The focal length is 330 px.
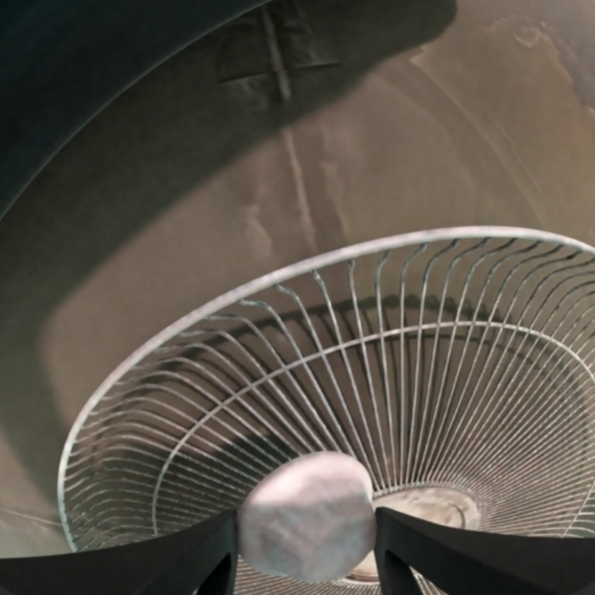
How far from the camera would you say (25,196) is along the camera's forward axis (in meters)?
0.139

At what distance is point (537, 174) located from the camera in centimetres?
14.1

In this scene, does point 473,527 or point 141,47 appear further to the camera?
point 473,527

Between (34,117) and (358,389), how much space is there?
17.3 cm

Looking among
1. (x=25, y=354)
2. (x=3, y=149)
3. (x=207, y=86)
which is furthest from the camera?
(x=25, y=354)

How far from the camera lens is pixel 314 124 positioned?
0.451ft

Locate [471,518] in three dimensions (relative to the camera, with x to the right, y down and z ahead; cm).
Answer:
(12.2, 15.5, 17.3)

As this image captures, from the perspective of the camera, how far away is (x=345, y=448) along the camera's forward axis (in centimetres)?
16.7

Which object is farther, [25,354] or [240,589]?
[240,589]

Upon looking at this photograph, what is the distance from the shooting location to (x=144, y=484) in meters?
0.154

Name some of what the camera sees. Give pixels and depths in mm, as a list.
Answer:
- fan blade cap nut (296, 515): 73 mm

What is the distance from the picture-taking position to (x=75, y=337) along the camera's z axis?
0.154 metres

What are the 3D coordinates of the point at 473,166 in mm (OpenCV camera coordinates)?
(89, -66, 141)

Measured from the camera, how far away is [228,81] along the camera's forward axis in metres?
0.132

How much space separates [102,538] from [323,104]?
339 millimetres

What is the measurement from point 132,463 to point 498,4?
37.0 cm

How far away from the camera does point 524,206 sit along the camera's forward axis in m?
0.145

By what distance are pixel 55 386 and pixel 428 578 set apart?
209mm
